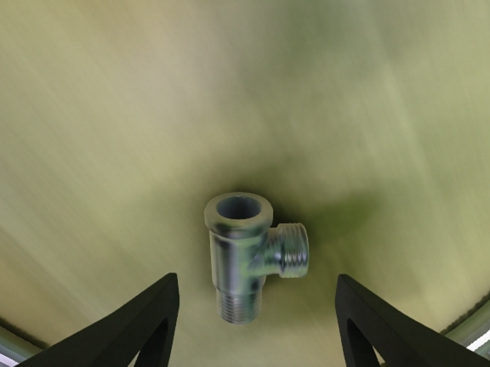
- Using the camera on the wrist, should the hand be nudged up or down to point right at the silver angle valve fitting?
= up
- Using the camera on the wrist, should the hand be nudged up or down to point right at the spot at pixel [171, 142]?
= up
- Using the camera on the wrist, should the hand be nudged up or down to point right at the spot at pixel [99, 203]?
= up
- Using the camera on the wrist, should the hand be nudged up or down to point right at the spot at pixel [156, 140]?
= up
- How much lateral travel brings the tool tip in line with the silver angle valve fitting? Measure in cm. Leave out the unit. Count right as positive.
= -0.3
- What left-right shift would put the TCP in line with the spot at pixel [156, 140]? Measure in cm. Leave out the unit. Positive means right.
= -4.0
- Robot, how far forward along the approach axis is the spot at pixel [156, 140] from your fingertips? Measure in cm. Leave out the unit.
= 3.2
